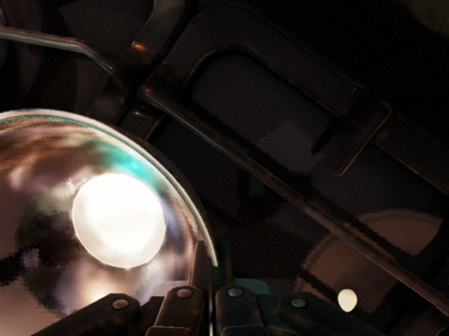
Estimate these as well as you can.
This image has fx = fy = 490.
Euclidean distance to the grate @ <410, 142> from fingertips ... 0.13 m.
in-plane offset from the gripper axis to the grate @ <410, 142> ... Right 0.10 m / up 0.03 m.
